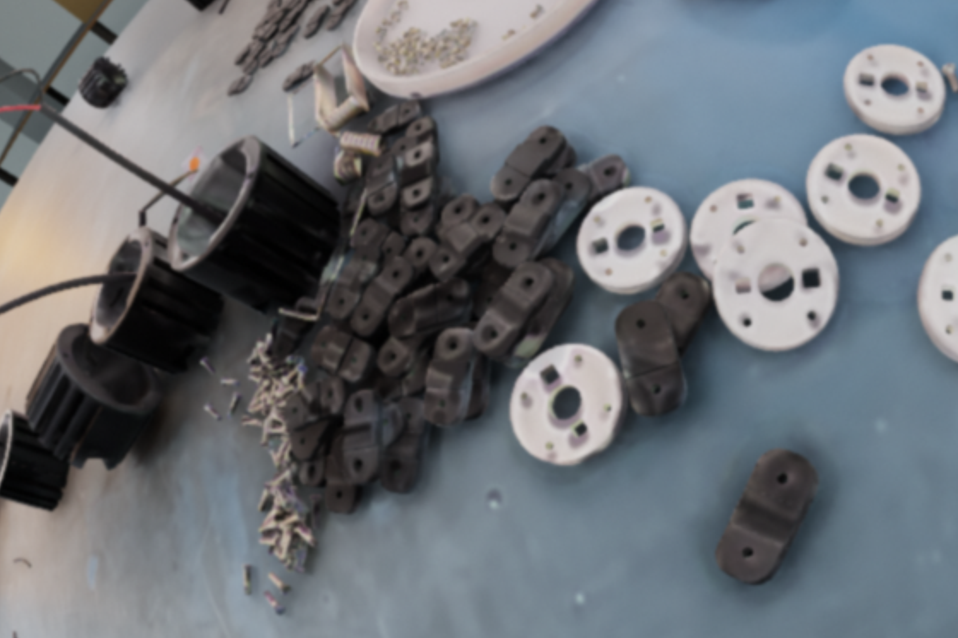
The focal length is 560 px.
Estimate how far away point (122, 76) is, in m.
0.554
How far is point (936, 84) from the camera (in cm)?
8.8
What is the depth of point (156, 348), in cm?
18.8
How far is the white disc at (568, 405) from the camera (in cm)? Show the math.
Physical span ≈ 2.6 cm
Edge pixels: (541, 460), (596, 349)
Span in pixels = √((596 − 541)² + (460 − 349)²) = 124 px
Depth = focal length × physical span / span in pixels = 560 × 2.6 / 124 = 11.7 cm
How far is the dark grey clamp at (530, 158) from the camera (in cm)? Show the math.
Physical span ≈ 2.4 cm
Edge pixels: (496, 197), (557, 130)
Span in pixels = √((557 − 496)² + (197 − 130)²) = 91 px
Depth = focal length × physical span / span in pixels = 560 × 2.4 / 91 = 14.8 cm
